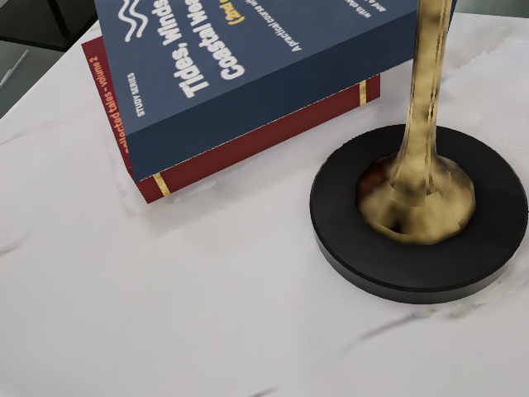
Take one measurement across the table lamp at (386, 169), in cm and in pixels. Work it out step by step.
Actual span ≈ 12.0 cm
Edge pixels: (310, 199), (473, 136)
Span in pixels = √((473 − 310)² + (199 − 136)²) = 175 px
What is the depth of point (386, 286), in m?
0.278
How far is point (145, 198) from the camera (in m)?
0.364
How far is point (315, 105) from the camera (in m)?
0.371
